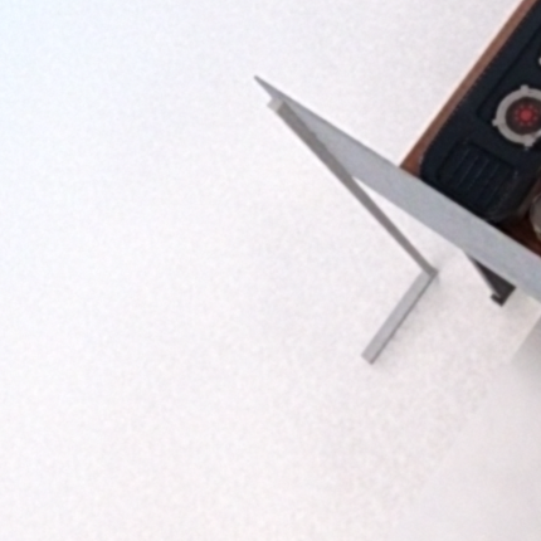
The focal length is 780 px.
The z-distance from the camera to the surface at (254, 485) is 187 cm.
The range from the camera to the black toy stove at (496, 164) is 102 cm.
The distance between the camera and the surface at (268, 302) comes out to 197 cm.
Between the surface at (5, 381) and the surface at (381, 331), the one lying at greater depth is the surface at (5, 381).
